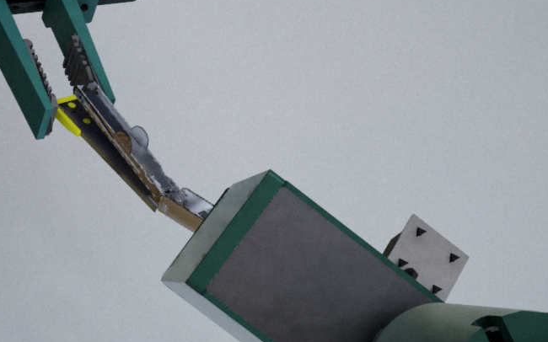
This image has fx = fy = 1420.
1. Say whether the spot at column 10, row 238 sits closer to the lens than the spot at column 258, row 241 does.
No
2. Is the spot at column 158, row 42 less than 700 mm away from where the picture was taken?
No
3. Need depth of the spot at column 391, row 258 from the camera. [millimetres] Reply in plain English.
The camera is 520 mm from the spot at column 391, row 258.
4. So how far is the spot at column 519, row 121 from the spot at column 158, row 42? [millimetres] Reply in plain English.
The distance is about 293 mm.
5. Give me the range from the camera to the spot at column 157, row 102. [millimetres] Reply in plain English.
Maybe 1059 mm.
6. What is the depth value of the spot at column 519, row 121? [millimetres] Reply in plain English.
Roughly 1135 mm from the viewpoint.
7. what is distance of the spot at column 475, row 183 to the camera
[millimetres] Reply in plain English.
It's about 1060 mm away.
